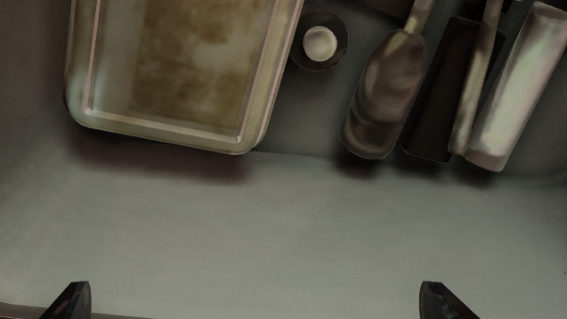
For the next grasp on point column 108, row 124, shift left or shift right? left
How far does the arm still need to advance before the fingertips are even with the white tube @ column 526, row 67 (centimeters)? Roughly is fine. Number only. 11
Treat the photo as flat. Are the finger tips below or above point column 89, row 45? Below
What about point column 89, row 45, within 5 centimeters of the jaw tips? Nope
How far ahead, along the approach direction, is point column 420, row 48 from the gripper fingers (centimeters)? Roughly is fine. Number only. 11
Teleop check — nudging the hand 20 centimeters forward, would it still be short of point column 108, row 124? Nope
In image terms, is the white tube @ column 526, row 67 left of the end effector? Nope
